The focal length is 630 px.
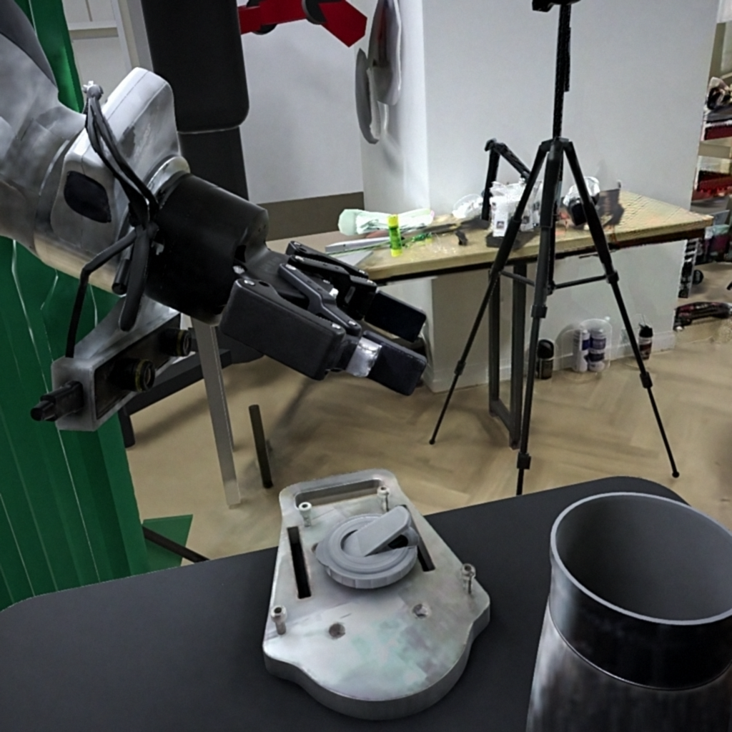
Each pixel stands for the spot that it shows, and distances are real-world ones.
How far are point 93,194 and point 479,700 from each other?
0.425 meters

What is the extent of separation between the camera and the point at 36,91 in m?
0.298

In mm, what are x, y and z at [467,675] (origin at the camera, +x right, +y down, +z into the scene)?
(78, 238, 486)

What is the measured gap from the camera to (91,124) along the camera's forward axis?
0.915ft

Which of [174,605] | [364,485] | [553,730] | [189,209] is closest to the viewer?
[553,730]

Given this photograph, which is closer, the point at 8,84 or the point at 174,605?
the point at 8,84

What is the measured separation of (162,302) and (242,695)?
0.315 meters

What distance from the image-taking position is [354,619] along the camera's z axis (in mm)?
516

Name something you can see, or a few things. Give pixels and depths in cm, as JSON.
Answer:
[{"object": "grey pitcher lid", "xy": [392, 547], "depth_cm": 58.1}]

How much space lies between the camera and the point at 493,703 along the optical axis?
46.4 centimetres

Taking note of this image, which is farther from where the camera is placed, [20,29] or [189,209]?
[189,209]

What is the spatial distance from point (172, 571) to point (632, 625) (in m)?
0.479

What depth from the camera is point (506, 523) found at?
63.9 cm

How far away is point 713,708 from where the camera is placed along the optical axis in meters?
0.262

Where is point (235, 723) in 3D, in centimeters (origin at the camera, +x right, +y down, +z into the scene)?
(-9.6, 26.2, 46.4)

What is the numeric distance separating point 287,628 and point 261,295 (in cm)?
32.6

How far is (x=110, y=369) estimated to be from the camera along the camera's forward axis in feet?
1.127

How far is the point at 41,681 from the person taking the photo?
509mm
